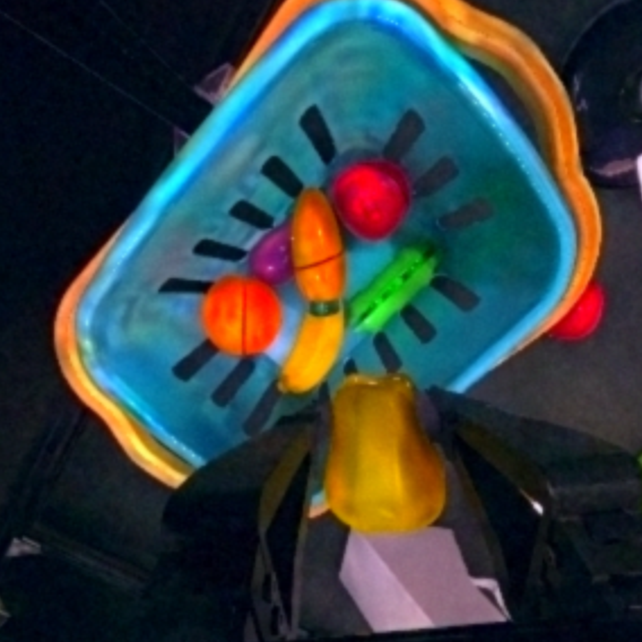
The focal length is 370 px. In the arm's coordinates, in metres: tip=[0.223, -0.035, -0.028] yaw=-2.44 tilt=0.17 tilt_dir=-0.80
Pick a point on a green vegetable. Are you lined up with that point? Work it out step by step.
Green vegetable: at (371, 319)
Spot straight below the gripper: (374, 385)
Offset right in the picture ≈ 0.008 m
Offset up in the picture ≈ 0.001 m
Picture right, in the arm's axes = (cos(yaw), sin(yaw)) = (cos(-2.44), sin(-2.44)) = (-0.764, -0.645)
Picture up, in the arm's axes = (-sin(yaw), cos(yaw)) = (0.645, -0.764)
Move = offset right * picture right + offset up * picture up = 0.008 * (-0.764, -0.645) + 0.001 * (0.645, -0.764) = (-0.005, -0.006) m
New position = tip + move = (0.223, -0.035) + (-0.005, -0.006) = (0.218, -0.041) m
Length of the move = sqrt((-0.005)^2 + (-0.006)^2) = 0.008 m
Lined up (within 0.02 m)? 0.008 < 0.02, so yes
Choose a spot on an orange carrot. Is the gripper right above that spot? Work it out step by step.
Orange carrot: at (317, 279)
Spot straight below the gripper: (374, 385)
Offset right in the picture ≈ -0.030 m
Offset up in the picture ≈ 0.039 m
Picture right, in the arm's axes = (cos(yaw), sin(yaw)) = (cos(-2.44), sin(-2.44)) = (-0.764, -0.645)
Picture up, in the arm's axes = (-sin(yaw), cos(yaw)) = (0.645, -0.764)
Move = offset right * picture right + offset up * picture up = -0.030 * (-0.764, -0.645) + 0.039 * (0.645, -0.764) = (0.048, -0.010) m
New position = tip + move = (0.223, -0.035) + (0.048, -0.010) = (0.271, -0.045) m
Length of the move = sqrt(0.048^2 + (-0.010)^2) = 0.049 m
Lined up (within 0.02 m)? 0.049 >= 0.02, so no
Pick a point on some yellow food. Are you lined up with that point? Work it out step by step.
Yellow food: at (317, 340)
Spot straight below the gripper: (374, 385)
Offset right in the picture ≈ -0.037 m
Offset up in the picture ≈ -0.009 m (as if seen from straight overhead; perspective puts the point's pixel above the landing spot)
Picture right, in the arm's axes = (cos(yaw), sin(yaw)) = (cos(-2.44), sin(-2.44)) = (-0.764, -0.645)
Picture up, in the arm's axes = (-sin(yaw), cos(yaw)) = (0.645, -0.764)
Move = offset right * picture right + offset up * picture up = -0.037 * (-0.764, -0.645) + (-0.009) * (0.645, -0.764) = (0.022, 0.031) m
New position = tip + move = (0.223, -0.035) + (0.022, 0.031) = (0.245, -0.004) m
Length of the move = sqrt(0.022^2 + 0.031^2) = 0.038 m
Lined up (within 0.02 m)? 0.038 >= 0.02, so no
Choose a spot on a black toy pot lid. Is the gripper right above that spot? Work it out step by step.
Black toy pot lid: at (618, 77)
Spot straight below the gripper: (374, 385)
Offset right in the picture ≈ 0.183 m
Offset up in the picture ≈ 0.150 m
Picture right, in the arm's axes = (cos(yaw), sin(yaw)) = (cos(-2.44), sin(-2.44)) = (-0.764, -0.645)
Picture up, in the arm's axes = (-sin(yaw), cos(yaw)) = (0.645, -0.764)
Move = offset right * picture right + offset up * picture up = 0.183 * (-0.764, -0.645) + 0.150 * (0.645, -0.764) = (-0.043, -0.233) m
New position = tip + move = (0.223, -0.035) + (-0.043, -0.233) = (0.180, -0.268) m
Length of the move = sqrt((-0.043)^2 + (-0.233)^2) = 0.237 m
Lined up (within 0.02 m)? 0.237 >= 0.02, so no
